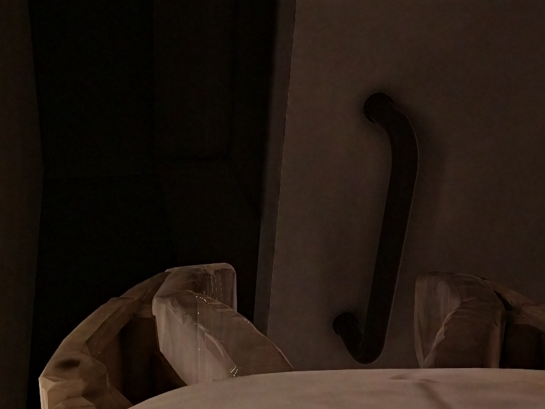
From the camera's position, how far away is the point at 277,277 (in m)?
0.250

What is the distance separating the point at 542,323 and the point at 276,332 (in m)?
0.146

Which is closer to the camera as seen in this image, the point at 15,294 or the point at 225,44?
the point at 15,294

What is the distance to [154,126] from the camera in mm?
855

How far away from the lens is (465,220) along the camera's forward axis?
259 mm

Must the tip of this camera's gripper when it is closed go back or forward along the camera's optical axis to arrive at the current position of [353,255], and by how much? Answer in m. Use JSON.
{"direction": "forward", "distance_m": 0.075}

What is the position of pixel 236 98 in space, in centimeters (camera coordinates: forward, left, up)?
(83.7, 4.3, 12.9)

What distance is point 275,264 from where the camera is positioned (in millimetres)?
247

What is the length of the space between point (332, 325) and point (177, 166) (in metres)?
0.621

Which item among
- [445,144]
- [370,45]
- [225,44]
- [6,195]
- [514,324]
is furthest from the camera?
[225,44]

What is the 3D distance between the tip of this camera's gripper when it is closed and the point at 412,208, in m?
0.085

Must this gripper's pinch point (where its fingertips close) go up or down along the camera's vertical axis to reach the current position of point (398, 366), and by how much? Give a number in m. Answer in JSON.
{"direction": "down", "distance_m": 0.042}

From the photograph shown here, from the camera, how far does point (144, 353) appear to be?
0.131 m

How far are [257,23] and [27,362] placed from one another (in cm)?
39.9

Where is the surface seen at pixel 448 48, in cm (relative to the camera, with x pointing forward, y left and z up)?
(22.4, -5.7, 5.1)

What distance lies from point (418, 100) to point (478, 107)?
0.076 ft

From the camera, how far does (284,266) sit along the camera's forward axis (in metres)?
0.248

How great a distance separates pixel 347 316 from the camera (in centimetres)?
26.4

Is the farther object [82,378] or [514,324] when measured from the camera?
[514,324]

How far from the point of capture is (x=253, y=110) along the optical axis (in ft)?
2.485

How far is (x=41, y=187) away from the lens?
79.5 centimetres

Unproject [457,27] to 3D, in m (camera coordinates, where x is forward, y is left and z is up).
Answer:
(0.221, -0.059, 0.057)

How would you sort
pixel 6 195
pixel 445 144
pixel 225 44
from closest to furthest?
pixel 445 144 → pixel 6 195 → pixel 225 44

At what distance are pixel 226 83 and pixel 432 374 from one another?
31.72 inches

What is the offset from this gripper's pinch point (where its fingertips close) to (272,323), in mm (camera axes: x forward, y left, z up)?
(81, 14, -19)

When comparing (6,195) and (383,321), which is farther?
(6,195)

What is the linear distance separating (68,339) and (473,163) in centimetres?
18.1
